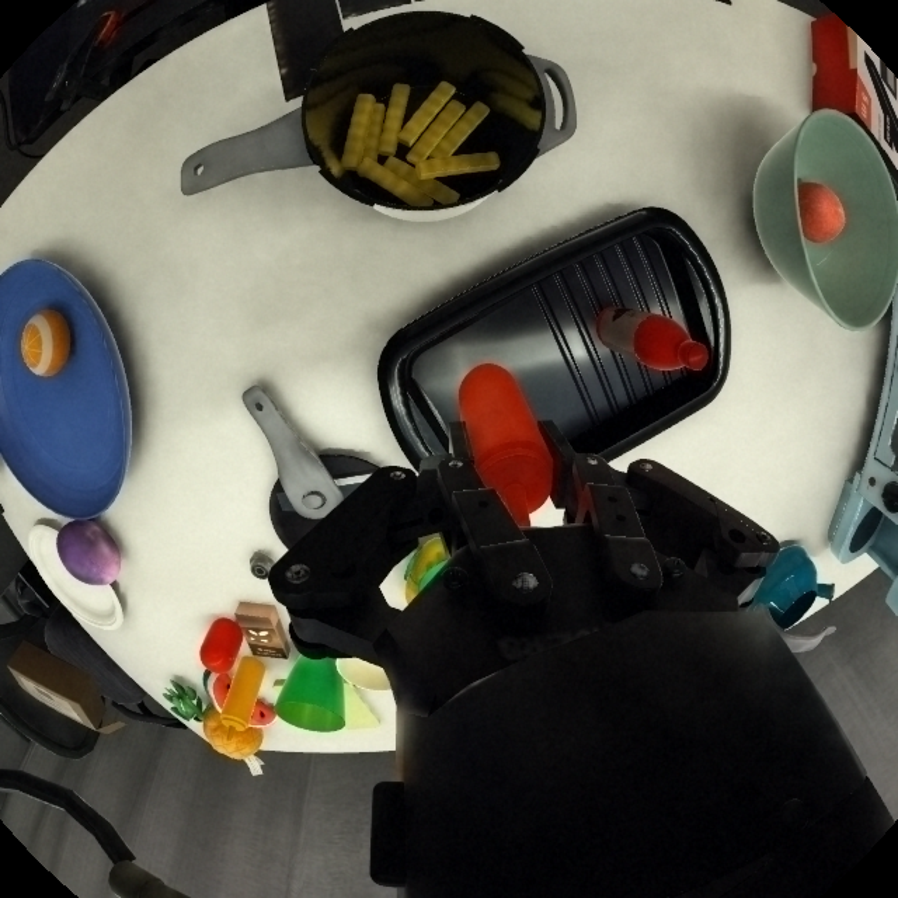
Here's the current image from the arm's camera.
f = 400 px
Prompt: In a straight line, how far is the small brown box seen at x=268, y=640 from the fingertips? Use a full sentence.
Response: The distance separating the small brown box seen at x=268, y=640 from the fingertips is 0.359 m.

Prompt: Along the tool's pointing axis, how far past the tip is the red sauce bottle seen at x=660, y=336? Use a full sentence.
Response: Along where the gripper points, the separation between its tips and the red sauce bottle seen at x=660, y=336 is 0.037 m.

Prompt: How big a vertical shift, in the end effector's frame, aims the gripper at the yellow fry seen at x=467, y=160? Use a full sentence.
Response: In the tool frame, the up-or-down offset from the tool line to the yellow fry seen at x=467, y=160 is 0.139 m up.

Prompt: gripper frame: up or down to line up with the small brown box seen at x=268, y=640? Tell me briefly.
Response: Shift down.

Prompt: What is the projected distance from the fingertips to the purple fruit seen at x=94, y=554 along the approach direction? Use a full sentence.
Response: The remaining forward travel before the fingers are even with the purple fruit seen at x=94, y=554 is 0.068 m.

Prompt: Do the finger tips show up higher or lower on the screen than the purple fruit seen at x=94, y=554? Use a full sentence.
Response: In the picture, the finger tips appear higher than the purple fruit seen at x=94, y=554.

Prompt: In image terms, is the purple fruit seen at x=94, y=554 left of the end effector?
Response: Yes

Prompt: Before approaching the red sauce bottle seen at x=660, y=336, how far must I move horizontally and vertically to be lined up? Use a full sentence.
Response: Lining up the fingers on the red sauce bottle seen at x=660, y=336 means moving them 0.093 m right and 0.043 m up.

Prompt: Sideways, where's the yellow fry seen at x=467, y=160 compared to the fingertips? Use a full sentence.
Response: The left/right displacement of the yellow fry seen at x=467, y=160 relative to the tool tip is 0.008 m left.

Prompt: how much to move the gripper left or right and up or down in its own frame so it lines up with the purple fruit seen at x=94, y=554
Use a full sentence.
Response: It's 0.381 m left and 0.151 m down in the gripper's frame.

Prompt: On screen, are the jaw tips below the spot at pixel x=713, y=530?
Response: No.

